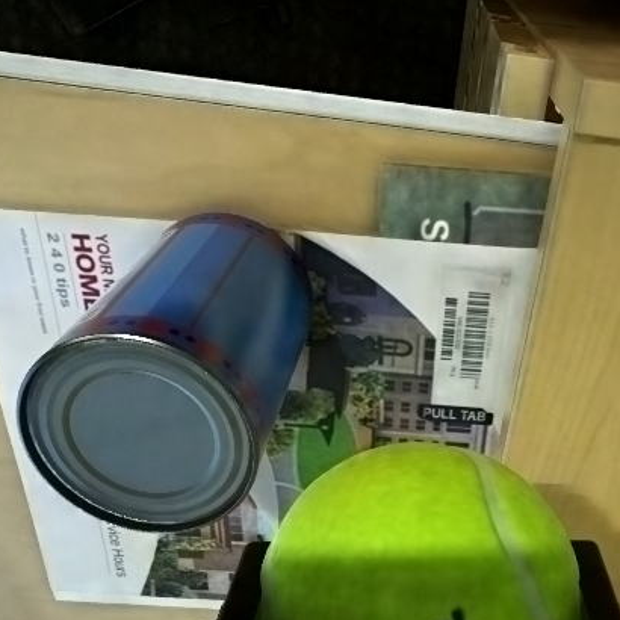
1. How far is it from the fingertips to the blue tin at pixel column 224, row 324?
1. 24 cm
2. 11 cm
2. 11 cm
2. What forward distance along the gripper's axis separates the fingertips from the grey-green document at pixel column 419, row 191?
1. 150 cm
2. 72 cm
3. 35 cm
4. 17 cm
4. 17 cm
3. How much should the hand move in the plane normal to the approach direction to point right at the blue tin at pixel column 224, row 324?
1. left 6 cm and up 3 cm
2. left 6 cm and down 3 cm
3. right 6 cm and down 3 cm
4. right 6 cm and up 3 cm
1. left 6 cm and up 3 cm
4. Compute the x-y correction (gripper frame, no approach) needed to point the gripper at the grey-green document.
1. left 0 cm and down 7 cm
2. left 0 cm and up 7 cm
2. left 0 cm and up 7 cm
